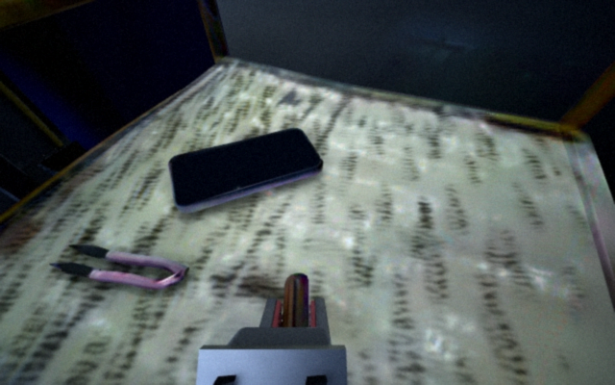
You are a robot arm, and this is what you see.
In the wrist camera image, what side-to-side and up-down translation aligns the tool tip with the black smartphone @ 256,168? 0.043 metres left and 0.067 metres up
What's the forward offset of the black smartphone @ 256,168 from the fingertips along the tool axis? 0.115 metres
